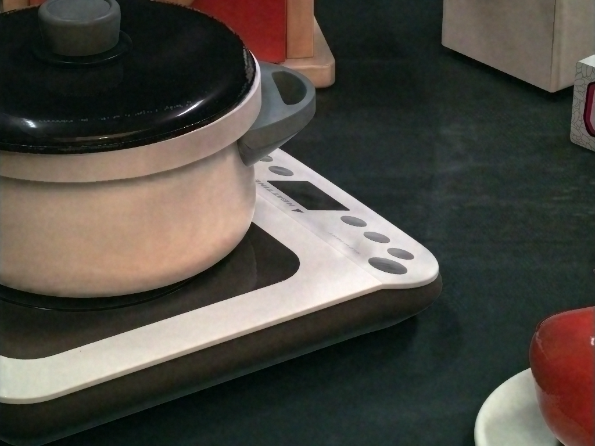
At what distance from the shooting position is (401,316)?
688 mm

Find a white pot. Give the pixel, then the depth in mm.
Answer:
(82, 250), 645 mm

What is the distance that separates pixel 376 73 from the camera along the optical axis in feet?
2.98

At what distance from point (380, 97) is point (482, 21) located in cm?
5.9

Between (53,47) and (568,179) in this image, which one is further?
(568,179)

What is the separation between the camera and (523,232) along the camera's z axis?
77.8cm

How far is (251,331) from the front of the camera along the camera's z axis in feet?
2.14

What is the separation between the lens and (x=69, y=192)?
63.7 centimetres

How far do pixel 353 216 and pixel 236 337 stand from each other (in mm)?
102

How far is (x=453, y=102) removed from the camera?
34.74 inches

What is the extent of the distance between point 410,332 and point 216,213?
93 millimetres

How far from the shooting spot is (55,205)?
0.64m

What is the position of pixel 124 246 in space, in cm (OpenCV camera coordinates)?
(-5.5, 0.7, 64.7)

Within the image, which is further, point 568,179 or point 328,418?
point 568,179

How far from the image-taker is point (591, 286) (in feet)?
2.44

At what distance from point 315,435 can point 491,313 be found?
0.10 metres

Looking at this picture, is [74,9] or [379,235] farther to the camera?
[379,235]

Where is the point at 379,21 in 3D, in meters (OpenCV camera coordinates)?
(0.039, -0.095, 0.963)
